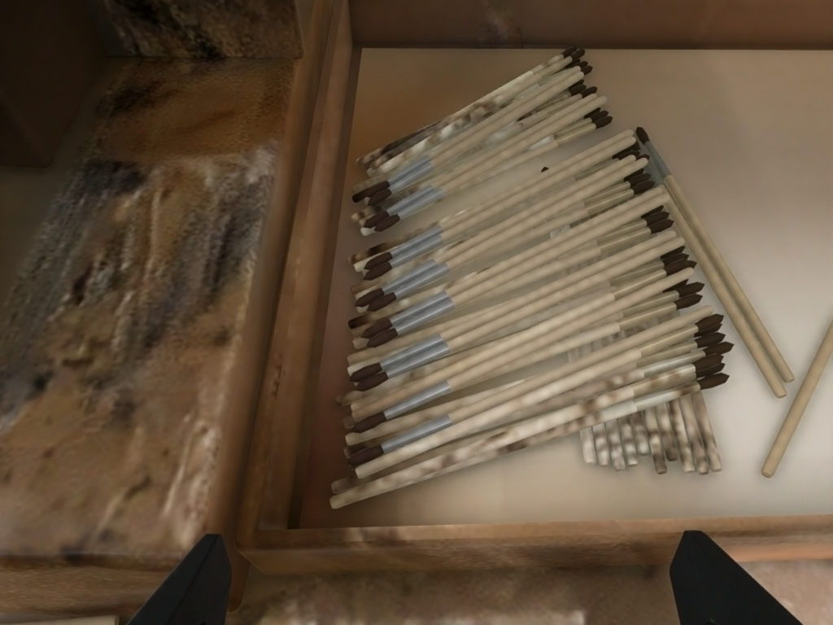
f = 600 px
the paintbrush at pixel [642, 351] L/R of the gripper: right
the wooden tray at pixel [356, 552] L/R of the gripper: left
the small paintbrush at pixel [472, 164] L/R of the gripper: right
pixel [43, 142] L/R of the gripper: left
